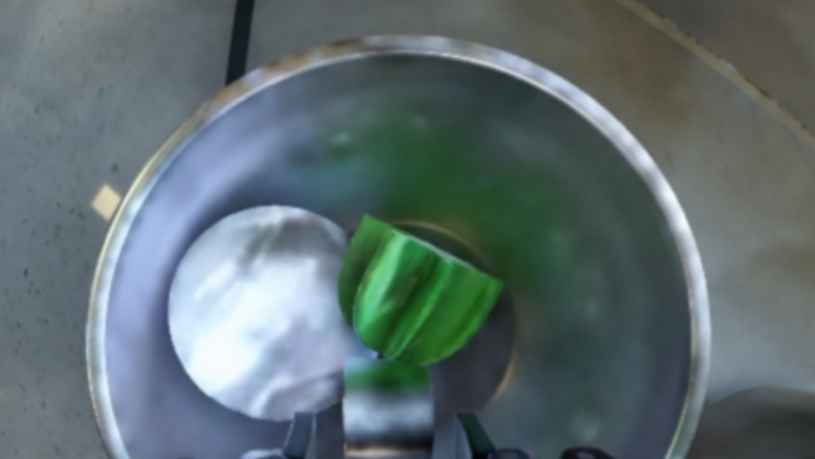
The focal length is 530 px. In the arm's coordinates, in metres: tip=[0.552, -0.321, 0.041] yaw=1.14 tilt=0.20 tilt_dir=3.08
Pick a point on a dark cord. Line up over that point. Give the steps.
Dark cord: at (248, 4)
Spot straight below the gripper: (386, 413)
Offset right in the image ≈ -0.058 m
Offset up in the image ≈ 0.174 m
Image right, in the arm's axes = (cos(yaw), sin(yaw)) = (cos(1.14), sin(1.14)) = (0.418, 0.909)
Image up, in the arm's axes = (-sin(yaw), cos(yaw)) = (-0.909, 0.418)
Move = offset right × image right + offset up × image up = -0.058 × (0.418, 0.909) + 0.174 × (-0.909, 0.418) = (-0.182, 0.020) m
New position = tip + move = (0.552, -0.321) + (-0.182, 0.020) = (0.370, -0.301) m
Distance to move = √((-0.182)² + 0.020²) = 0.183 m
Lined up before the move (within 0.02 m)? 0.183 ≥ 0.02, so no
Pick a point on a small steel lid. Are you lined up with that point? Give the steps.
Small steel lid: at (281, 343)
Spot straight below the gripper: (386, 413)
Offset right in the image ≈ -0.037 m
Offset up in the image ≈ 0.033 m
Image right, in the arm's axes = (cos(yaw), sin(yaw)) = (cos(1.14), sin(1.14)) = (0.418, 0.909)
Image up, in the arm's axes = (-sin(yaw), cos(yaw)) = (-0.909, 0.418)
Move = offset right × image right + offset up × image up = -0.037 × (0.418, 0.909) + 0.033 × (-0.909, 0.418) = (-0.045, -0.020) m
New position = tip + move = (0.552, -0.321) + (-0.045, -0.020) = (0.507, -0.341) m
Distance to move = √((-0.045)² + (-0.020)²) = 0.049 m
Lined up (within 0.02 m)? 0.049 ≥ 0.02, so no
